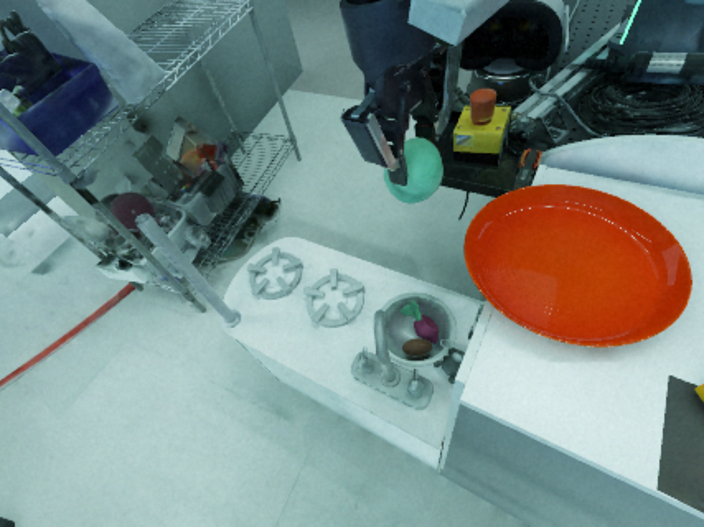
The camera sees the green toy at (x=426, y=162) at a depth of 15.0 inches.
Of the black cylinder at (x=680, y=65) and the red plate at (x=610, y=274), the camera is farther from the black cylinder.
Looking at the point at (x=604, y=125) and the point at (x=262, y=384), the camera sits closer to the point at (x=604, y=125).
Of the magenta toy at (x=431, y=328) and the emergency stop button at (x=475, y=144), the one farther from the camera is the magenta toy.
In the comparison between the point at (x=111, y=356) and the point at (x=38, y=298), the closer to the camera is the point at (x=111, y=356).
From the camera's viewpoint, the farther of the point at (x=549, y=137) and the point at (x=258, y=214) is the point at (x=258, y=214).
